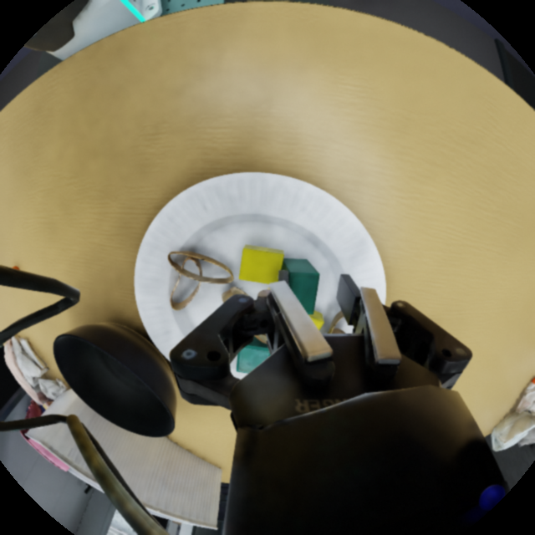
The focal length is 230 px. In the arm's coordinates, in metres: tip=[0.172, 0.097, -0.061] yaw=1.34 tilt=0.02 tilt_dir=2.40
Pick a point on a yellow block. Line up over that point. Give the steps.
Yellow block: pixel (263, 263)
Where the gripper would land: (312, 282)
Gap right in the picture ≈ -0.038 m
Gap up in the picture ≈ 0.010 m
Picture right, in the arm's axes = (cos(yaw), sin(yaw)) = (cos(1.34), sin(1.34)) = (0.229, 0.973)
Picture up, in the arm's axes = (-sin(yaw), cos(yaw)) = (-0.973, 0.229)
Move = gap right * picture right + gap up * picture up = -0.038 * (0.229, 0.973) + 0.010 * (-0.973, 0.229) = (-0.018, -0.035) m
Goal = tip + move = (0.172, 0.097) + (-0.018, -0.035) = (0.154, 0.062) m
Distance to move = sqrt((-0.018)^2 + (-0.035)^2) = 0.039 m
Lined up before moving (within 0.02 m)? 0.039 >= 0.02, so no
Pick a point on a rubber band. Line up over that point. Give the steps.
Rubber band: pixel (189, 254)
Where the gripper would land: (312, 282)
Gap right in the picture ≈ -0.098 m
Gap up in the picture ≈ 0.016 m
Picture right, in the arm's axes = (cos(yaw), sin(yaw)) = (cos(1.34), sin(1.34)) = (0.229, 0.973)
Picture up, in the arm's axes = (-sin(yaw), cos(yaw)) = (-0.973, 0.229)
Move = gap right * picture right + gap up * picture up = -0.098 * (0.229, 0.973) + 0.016 * (-0.973, 0.229) = (-0.038, -0.092) m
Goal = tip + move = (0.172, 0.097) + (-0.038, -0.092) = (0.134, 0.005) m
Distance to move = sqrt((-0.038)^2 + (-0.092)^2) = 0.100 m
Lined up before moving (within 0.02 m)? 0.100 >= 0.02, so no
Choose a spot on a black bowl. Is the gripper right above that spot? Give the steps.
Black bowl: pixel (128, 380)
Where the gripper would land: (312, 282)
Gap right in the picture ≈ -0.228 m
Gap up in the picture ≈ -0.179 m
Picture right, in the arm's axes = (cos(yaw), sin(yaw)) = (cos(1.34), sin(1.34)) = (0.229, 0.973)
Picture up, in the arm's axes = (-sin(yaw), cos(yaw)) = (-0.973, 0.229)
Move = gap right * picture right + gap up * picture up = -0.228 * (0.229, 0.973) + (-0.179) * (-0.973, 0.229) = (0.122, -0.263) m
Goal = tip + move = (0.172, 0.097) + (0.122, -0.263) = (0.294, -0.166) m
Distance to move = sqrt(0.122^2 + (-0.263)^2) = 0.290 m
Lined up (within 0.02 m)? 0.290 >= 0.02, so no
